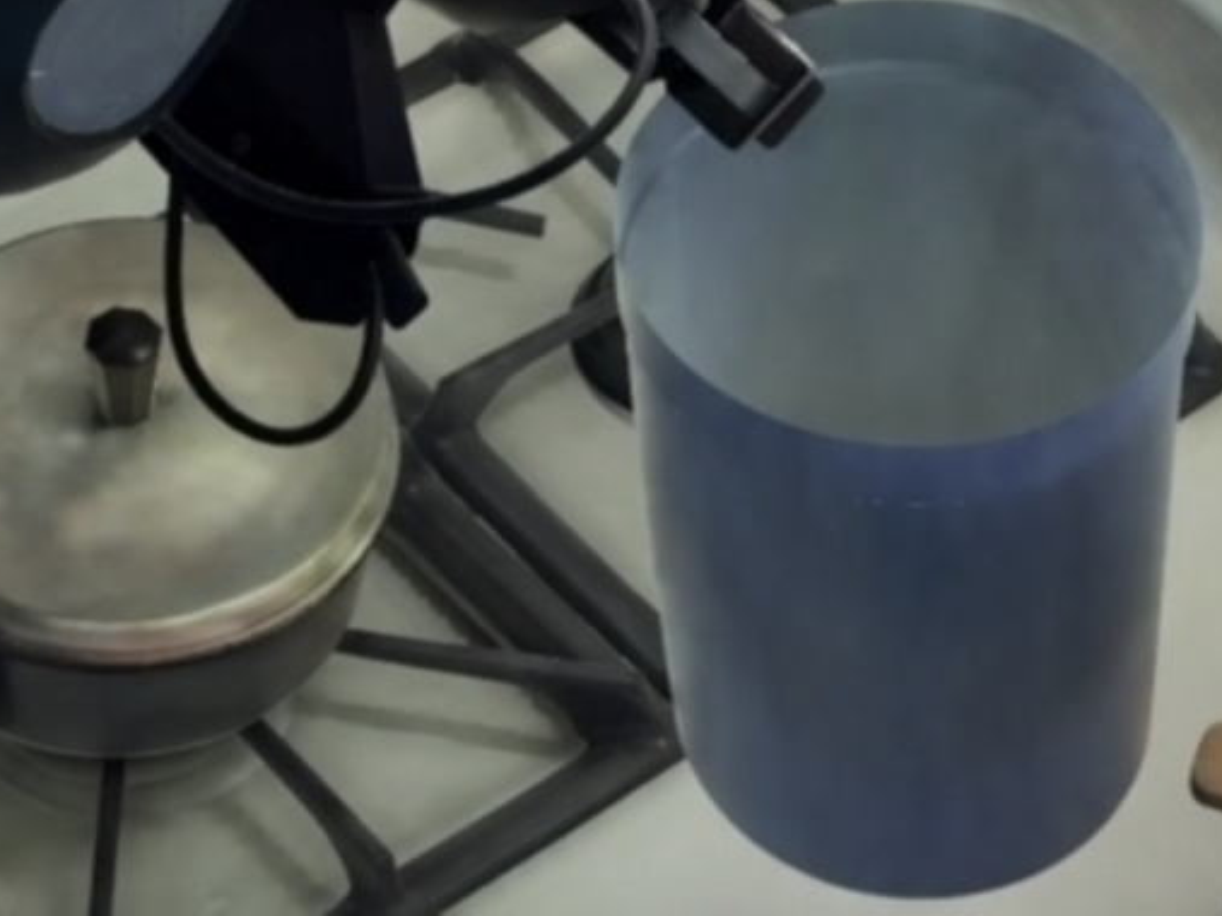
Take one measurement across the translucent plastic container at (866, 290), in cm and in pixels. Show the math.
Actual span ≈ 12.8 cm
Edges: (639, 448), (1173, 448)
Span in the image = 1173 − 639 = 534 px
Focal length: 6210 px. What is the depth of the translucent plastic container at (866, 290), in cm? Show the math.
Distance = focal length × actual span ÷ span in the image = 6210 × 12.8 ÷ 534 = 148.9 cm
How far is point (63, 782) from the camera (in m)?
1.84
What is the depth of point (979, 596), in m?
1.48
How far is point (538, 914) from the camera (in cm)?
179.8
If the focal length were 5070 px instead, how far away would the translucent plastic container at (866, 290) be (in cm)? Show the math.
Distance = focal length × actual span ÷ span in the image = 5070 × 12.8 ÷ 534 = 121.5 cm
